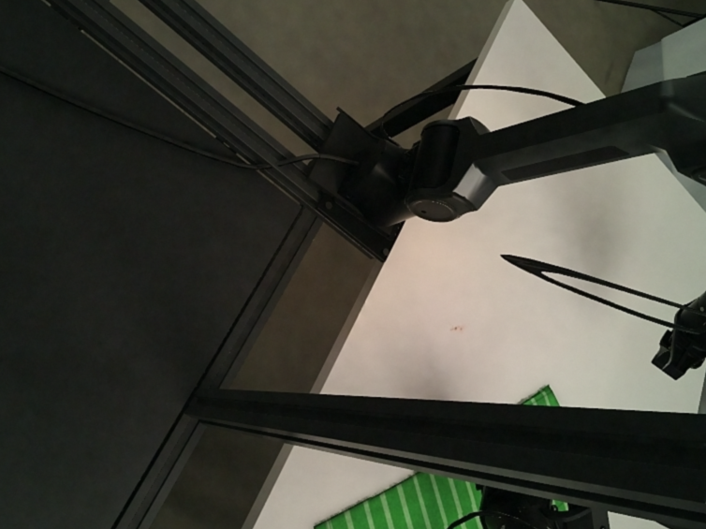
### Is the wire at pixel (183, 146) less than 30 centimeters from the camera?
no

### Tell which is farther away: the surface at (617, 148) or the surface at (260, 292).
the surface at (260, 292)

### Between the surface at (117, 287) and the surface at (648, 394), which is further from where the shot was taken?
the surface at (648, 394)

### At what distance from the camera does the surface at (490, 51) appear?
94.3 centimeters

